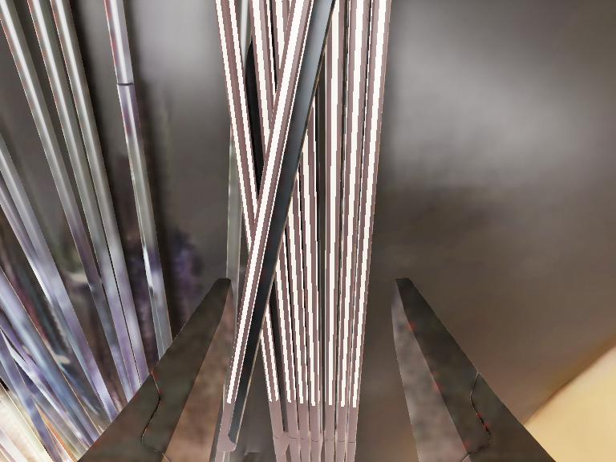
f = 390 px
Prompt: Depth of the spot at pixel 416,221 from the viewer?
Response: 11.7 centimeters.

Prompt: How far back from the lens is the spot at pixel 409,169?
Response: 10.7 centimeters.

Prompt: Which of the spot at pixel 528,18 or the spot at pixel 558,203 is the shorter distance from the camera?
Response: The spot at pixel 528,18.

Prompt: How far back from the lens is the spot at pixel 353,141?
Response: 9.0 centimeters.

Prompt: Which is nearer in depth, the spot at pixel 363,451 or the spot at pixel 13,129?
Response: The spot at pixel 13,129.

